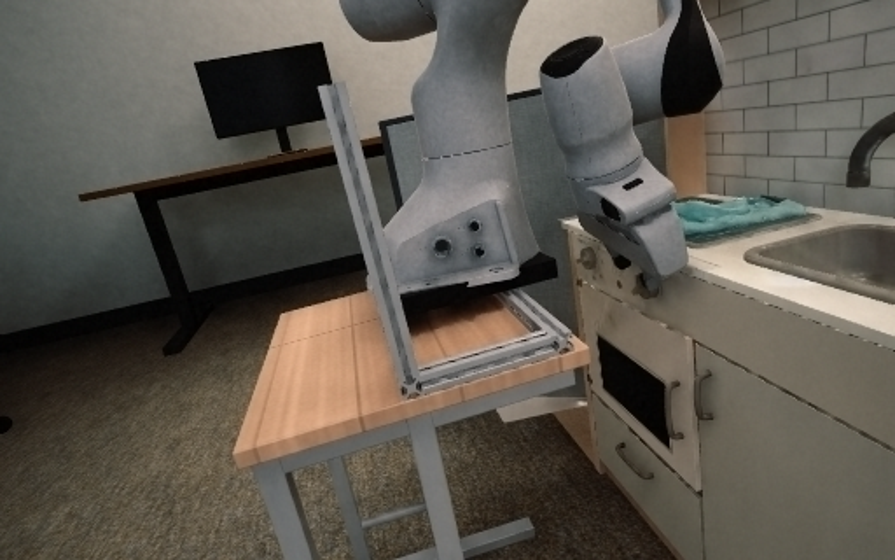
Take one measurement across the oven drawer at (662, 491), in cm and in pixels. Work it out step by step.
Real span ~ 30.4 cm
Endpoints: (592, 408), (704, 541)
Span in the image = sqrt((704 - 592)**2 + (541 - 408)**2) = 174 px
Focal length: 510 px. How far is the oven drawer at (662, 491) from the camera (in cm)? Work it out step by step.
Distance from the camera = focal length * real span / span in the image = 510 * 30.4 / 174 = 89.1 cm
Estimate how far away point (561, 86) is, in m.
0.527
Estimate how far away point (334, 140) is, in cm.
37.5
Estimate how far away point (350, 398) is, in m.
0.468
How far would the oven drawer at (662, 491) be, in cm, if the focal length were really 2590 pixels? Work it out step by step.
Distance from the camera = focal length * real span / span in the image = 2590 * 30.4 / 174 = 452.5 cm
